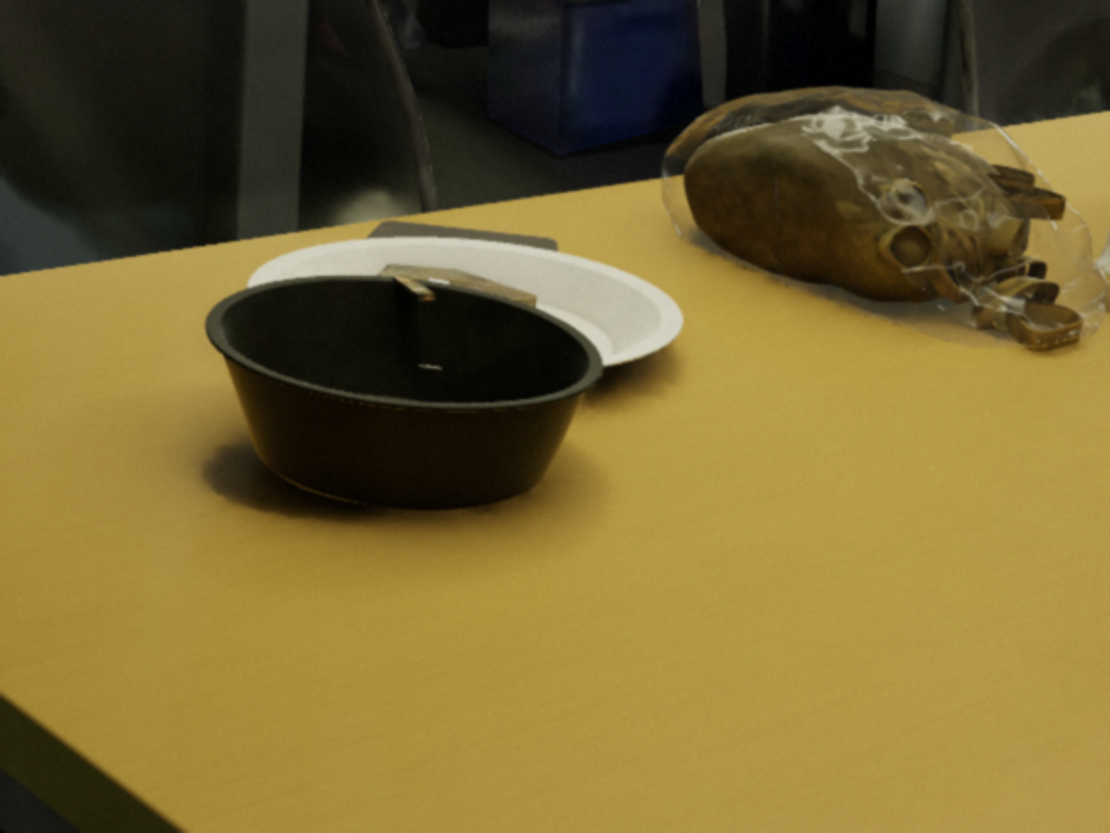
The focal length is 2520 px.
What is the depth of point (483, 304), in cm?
122.3
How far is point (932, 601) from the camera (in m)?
1.068
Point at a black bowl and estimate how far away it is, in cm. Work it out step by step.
Location: (384, 413)
Edges: (227, 367), (573, 417)
Apparent size = √((573 - 227)² + (417 - 367)²) = 350 px
True size ≈ 15.5 cm
Depth = focal length × true size / apparent size = 2520 × 15.5 / 350 = 111.6 cm
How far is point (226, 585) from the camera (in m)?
1.024
